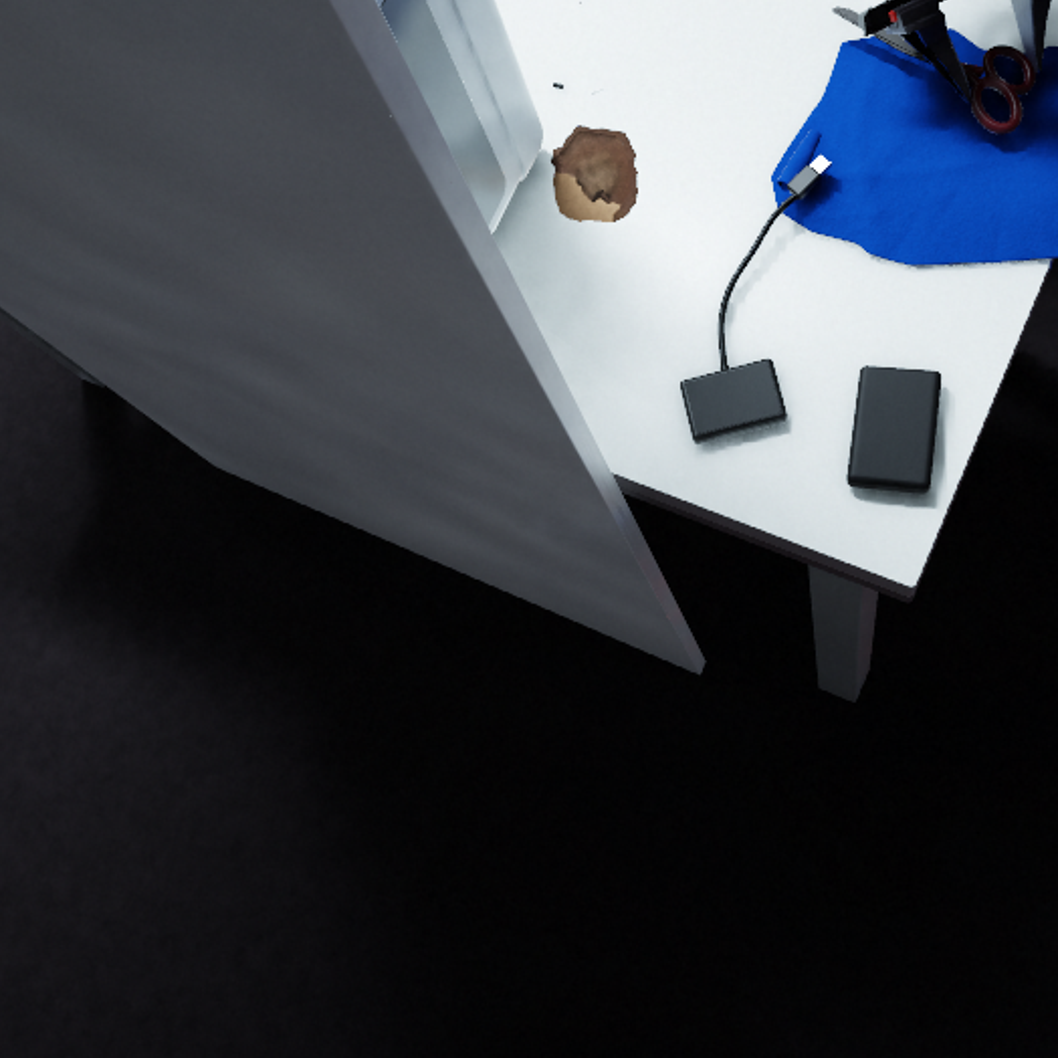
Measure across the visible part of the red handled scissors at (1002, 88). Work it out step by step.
Real size ≈ 4.8 cm
Endpoints: (971, 96), (1035, 81)
Size in pixels = √((1035 - 971)² + (96 - 81)²) = 66 px
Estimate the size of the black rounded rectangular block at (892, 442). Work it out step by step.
Real size ≈ 9.4 cm
Endpoints: (887, 490), (900, 367)
Size in pixels = √((900 - 887)² + (490 - 367)²) = 124 px
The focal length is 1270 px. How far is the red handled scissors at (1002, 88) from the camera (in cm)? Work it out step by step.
Depth = focal length · real size / size in pixels = 1270 · 4.8 / 66 = 92.4 cm
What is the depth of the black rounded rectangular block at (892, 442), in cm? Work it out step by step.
Depth = focal length · real size / size in pixels = 1270 · 9.4 / 124 = 96.3 cm
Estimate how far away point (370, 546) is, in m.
1.845
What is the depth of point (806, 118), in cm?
104.0
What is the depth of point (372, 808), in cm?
172.8
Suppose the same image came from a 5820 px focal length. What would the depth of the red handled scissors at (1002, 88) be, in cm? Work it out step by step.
Depth = focal length · real size / size in pixels = 5820 · 4.8 / 66 = 423.3 cm
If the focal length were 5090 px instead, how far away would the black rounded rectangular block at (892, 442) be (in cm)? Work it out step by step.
Depth = focal length · real size / size in pixels = 5090 · 9.4 / 124 = 385.9 cm
